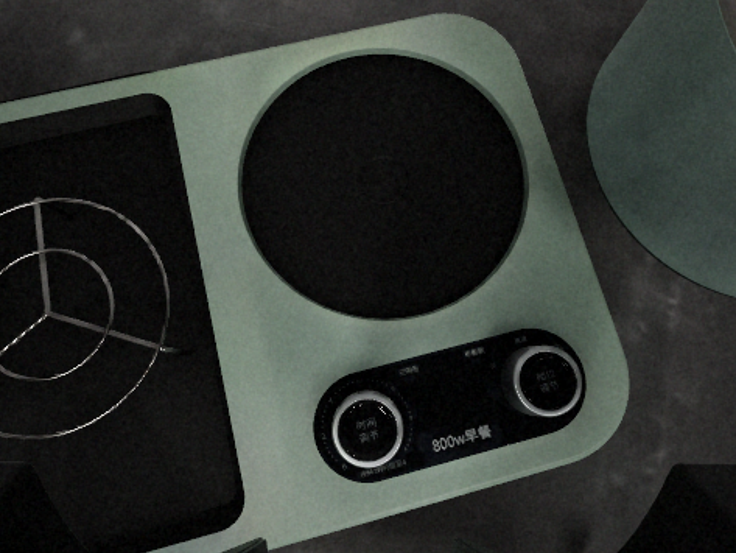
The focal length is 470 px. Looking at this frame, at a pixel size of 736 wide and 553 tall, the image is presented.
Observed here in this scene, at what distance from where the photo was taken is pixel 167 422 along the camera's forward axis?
0.232 meters

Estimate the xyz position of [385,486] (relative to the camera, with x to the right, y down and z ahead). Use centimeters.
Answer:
(0.8, 9.9, 21.8)

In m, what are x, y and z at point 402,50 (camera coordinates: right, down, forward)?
(0.020, -0.129, 0.270)

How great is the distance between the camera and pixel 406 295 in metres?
0.243

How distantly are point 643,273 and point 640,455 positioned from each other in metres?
0.113

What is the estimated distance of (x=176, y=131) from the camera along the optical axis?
256 millimetres

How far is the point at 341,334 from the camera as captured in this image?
23.3 cm

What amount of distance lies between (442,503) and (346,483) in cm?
8.2

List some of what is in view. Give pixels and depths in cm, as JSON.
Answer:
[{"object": "round wire rack", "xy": [167, 309], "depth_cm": 21.2}]

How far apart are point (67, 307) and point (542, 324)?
24.5cm

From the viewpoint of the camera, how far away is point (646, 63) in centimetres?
17.2

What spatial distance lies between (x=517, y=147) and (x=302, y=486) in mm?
210

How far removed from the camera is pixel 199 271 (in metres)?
0.246

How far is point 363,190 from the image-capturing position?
25.6 cm

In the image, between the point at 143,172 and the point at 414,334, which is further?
the point at 143,172

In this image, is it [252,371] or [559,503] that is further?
[559,503]

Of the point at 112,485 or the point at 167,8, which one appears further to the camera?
the point at 167,8

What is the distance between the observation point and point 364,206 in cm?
25.3
